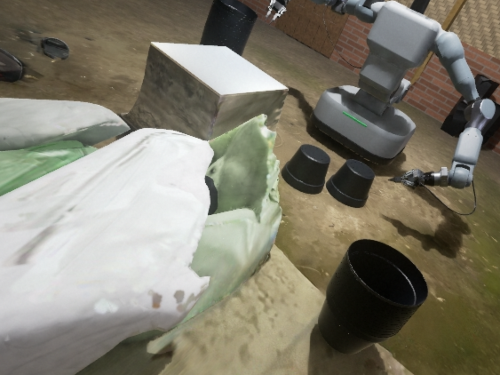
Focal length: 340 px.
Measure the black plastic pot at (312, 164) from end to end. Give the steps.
Actual size ≈ 22.9 cm
Endpoints: (298, 190), (313, 145)
Size in the image = √((313 − 298)² + (190 − 145)²) = 47 px
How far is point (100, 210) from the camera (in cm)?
72.4
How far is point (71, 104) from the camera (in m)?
0.969
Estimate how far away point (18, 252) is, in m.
0.605
